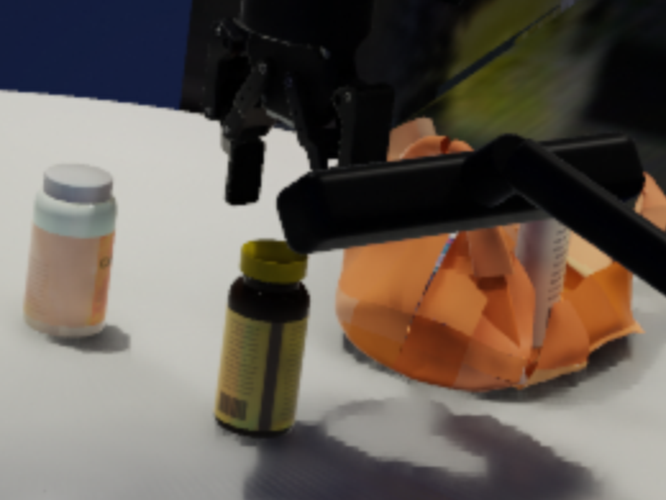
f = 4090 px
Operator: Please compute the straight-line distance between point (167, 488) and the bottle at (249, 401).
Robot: 10 centimeters
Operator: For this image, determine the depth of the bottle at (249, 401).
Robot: 236 centimeters
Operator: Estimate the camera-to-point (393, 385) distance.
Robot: 247 centimeters
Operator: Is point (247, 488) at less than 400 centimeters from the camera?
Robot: yes
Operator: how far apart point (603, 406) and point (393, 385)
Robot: 13 centimeters
